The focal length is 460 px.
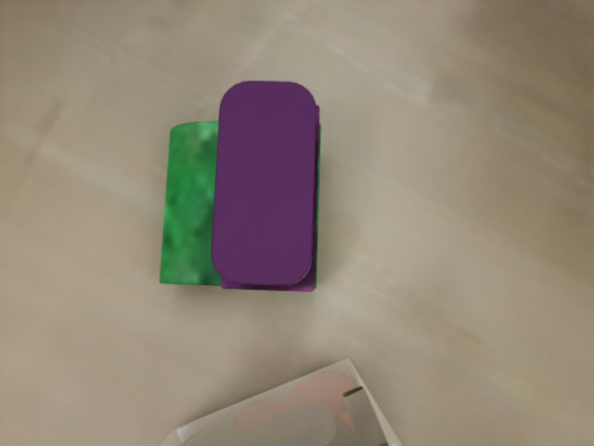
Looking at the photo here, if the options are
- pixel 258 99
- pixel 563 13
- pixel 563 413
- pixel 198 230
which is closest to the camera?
pixel 258 99

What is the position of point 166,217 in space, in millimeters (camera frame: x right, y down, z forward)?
(-51, -2, 179)

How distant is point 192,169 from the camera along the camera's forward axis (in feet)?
0.573

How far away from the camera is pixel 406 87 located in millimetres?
215

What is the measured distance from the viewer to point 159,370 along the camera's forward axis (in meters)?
0.202

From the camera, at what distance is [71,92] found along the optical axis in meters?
0.220

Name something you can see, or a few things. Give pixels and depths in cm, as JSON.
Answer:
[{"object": "purple toy block", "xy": [285, 170], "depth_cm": 13.1}]

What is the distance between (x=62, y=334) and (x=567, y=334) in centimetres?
22.1

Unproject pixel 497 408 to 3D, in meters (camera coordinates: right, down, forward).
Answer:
(0.085, 0.079, 0.195)

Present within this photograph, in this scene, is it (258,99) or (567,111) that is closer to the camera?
(258,99)

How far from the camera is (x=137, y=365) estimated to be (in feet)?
0.663

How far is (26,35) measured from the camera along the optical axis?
0.224 meters

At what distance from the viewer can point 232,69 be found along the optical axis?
21.9 cm

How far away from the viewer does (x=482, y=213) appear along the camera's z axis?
0.677 feet

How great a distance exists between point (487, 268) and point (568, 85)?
0.308 ft

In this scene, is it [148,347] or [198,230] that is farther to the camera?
[148,347]

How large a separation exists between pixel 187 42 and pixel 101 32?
4.3cm

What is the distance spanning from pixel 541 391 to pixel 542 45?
15.7 cm
